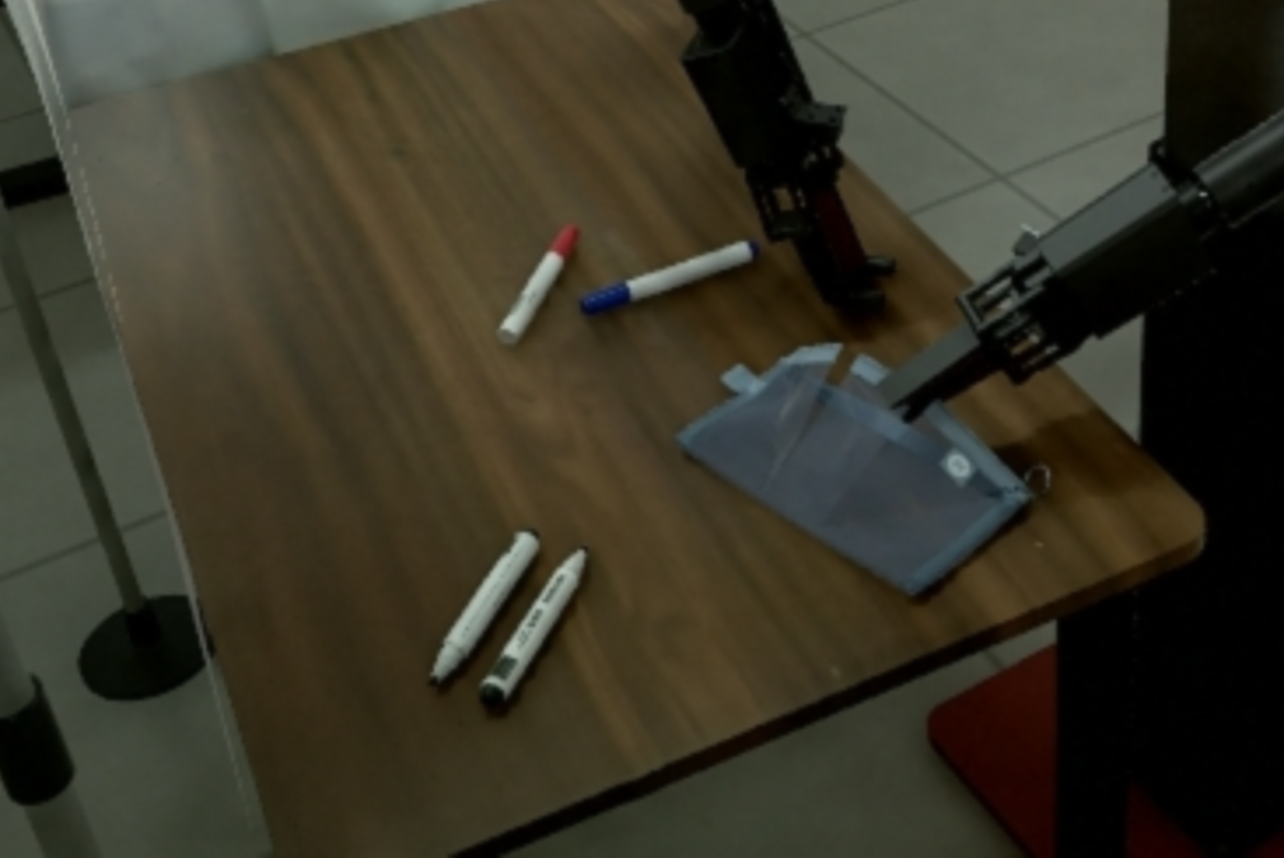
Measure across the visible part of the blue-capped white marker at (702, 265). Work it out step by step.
Real size ≈ 11.1 cm
Edges: (629, 290), (759, 247)
Size in pixels = √((759 - 629)² + (290 - 247)²) = 137 px
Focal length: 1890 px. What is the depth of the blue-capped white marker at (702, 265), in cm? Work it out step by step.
Distance from the camera = focal length · real size / size in pixels = 1890 · 11.1 / 137 = 153.1 cm
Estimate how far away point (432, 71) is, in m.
1.812
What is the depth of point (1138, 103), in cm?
314.2
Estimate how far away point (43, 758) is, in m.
0.796
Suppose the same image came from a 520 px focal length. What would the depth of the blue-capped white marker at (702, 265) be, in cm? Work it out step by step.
Distance from the camera = focal length · real size / size in pixels = 520 · 11.1 / 137 = 42.1 cm
